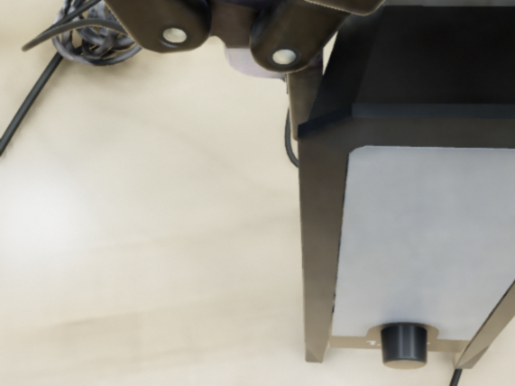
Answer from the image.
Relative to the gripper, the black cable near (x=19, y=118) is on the left.
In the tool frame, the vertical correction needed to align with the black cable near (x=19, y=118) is 57 millimetres up.
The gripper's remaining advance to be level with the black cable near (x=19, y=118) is 115 millimetres.
